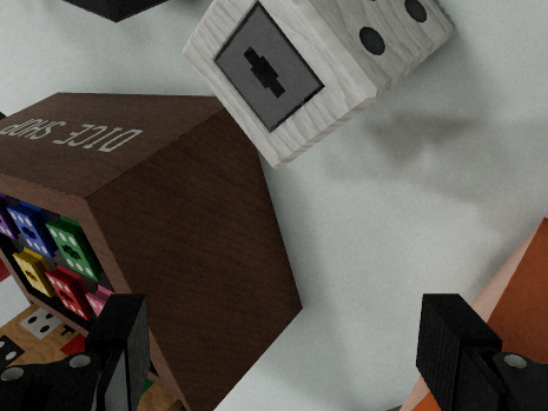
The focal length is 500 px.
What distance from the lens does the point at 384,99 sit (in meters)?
0.176

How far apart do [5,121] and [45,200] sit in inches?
5.03

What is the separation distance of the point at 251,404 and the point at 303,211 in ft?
0.787

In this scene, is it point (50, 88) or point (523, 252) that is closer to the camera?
point (523, 252)

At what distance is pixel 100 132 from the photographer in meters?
0.225

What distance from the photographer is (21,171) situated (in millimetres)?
207

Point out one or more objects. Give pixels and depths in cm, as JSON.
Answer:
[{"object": "white die", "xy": [358, 6], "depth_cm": 12.6}]

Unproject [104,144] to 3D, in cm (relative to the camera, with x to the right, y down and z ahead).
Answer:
(-7.2, -2.6, 21.0)

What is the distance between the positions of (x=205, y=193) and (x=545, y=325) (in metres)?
0.129

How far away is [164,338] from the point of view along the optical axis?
0.206 meters

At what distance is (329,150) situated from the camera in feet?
0.671

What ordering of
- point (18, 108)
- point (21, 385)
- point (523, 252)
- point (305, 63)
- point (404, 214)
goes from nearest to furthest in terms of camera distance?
point (21, 385) < point (305, 63) < point (523, 252) < point (404, 214) < point (18, 108)

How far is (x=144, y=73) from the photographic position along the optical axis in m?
0.253

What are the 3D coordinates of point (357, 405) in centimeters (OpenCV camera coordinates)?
(4.9, 11.9, 30.5)

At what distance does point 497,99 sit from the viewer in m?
0.152

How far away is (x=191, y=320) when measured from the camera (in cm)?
21.6

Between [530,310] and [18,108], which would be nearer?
[530,310]

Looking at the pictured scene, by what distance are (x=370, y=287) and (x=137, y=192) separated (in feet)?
0.384
